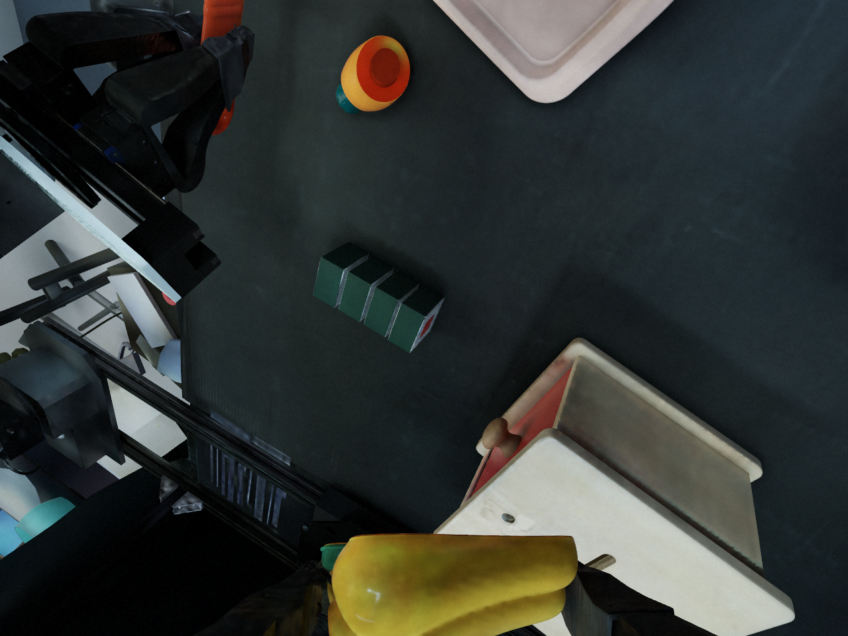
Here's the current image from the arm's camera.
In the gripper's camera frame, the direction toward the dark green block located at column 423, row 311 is up.
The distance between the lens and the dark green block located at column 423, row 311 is 13.2 inches.
